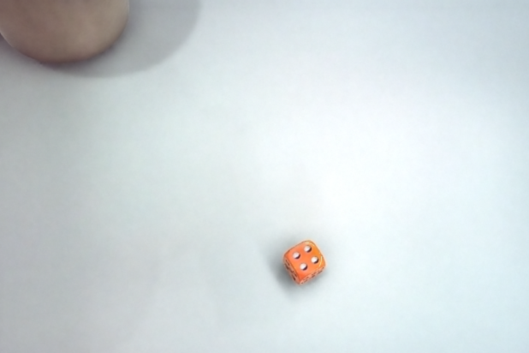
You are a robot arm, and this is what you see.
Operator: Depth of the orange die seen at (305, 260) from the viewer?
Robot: Approximately 8 inches.
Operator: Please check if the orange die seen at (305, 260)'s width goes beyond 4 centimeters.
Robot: No.
